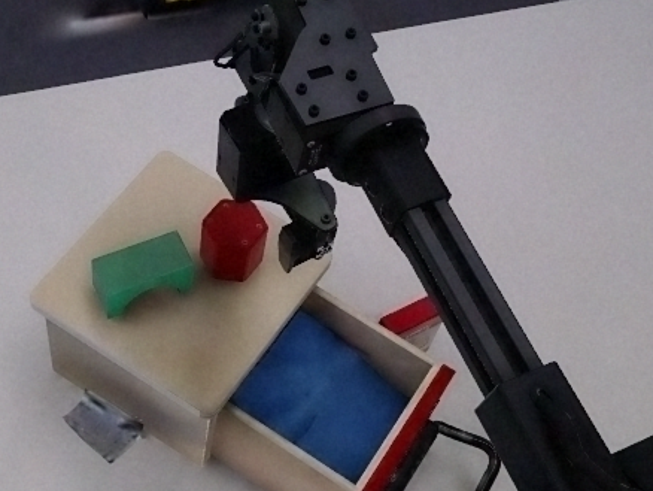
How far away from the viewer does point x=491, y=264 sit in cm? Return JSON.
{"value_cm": 83.3}
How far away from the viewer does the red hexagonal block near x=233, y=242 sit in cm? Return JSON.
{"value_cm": 63.2}
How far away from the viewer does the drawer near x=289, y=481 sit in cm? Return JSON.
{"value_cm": 66.0}
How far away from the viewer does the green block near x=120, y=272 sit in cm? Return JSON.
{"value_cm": 62.2}
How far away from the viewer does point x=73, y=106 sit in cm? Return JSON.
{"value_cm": 85.7}
